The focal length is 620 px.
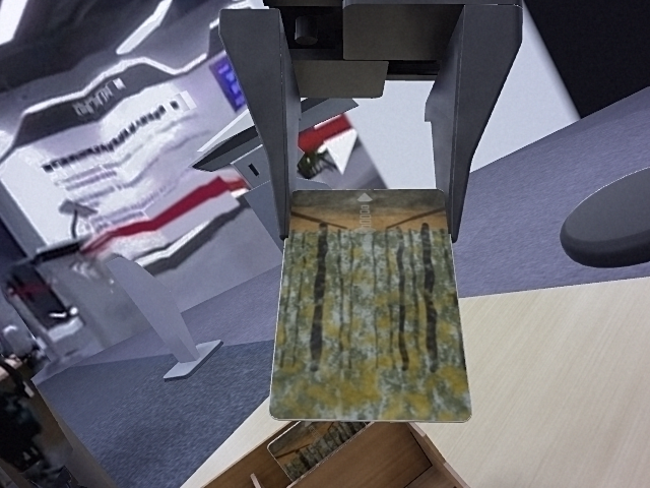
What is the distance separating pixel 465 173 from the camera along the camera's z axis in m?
0.202

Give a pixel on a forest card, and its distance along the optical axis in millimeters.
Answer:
[311,449], 359 millimeters

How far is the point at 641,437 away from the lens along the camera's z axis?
0.386 metres

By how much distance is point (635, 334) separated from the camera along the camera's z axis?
1.561 feet

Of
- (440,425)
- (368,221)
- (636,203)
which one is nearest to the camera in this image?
(368,221)

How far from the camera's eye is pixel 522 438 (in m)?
0.444

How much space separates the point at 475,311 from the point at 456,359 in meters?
0.496

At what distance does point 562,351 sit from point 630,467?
0.477ft

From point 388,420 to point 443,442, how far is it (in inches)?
13.96

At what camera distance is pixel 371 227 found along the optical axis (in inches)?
8.05

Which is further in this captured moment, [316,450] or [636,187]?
[636,187]

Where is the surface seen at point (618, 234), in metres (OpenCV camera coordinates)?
(0.543, -0.018, 1.150)

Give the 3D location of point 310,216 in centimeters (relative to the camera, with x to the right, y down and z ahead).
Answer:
(-0.5, -0.9, 20.9)

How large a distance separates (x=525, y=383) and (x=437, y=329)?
1.165ft

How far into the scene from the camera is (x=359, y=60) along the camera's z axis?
259 mm

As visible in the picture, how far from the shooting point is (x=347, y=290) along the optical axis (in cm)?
18.9

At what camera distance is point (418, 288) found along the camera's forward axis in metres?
0.188
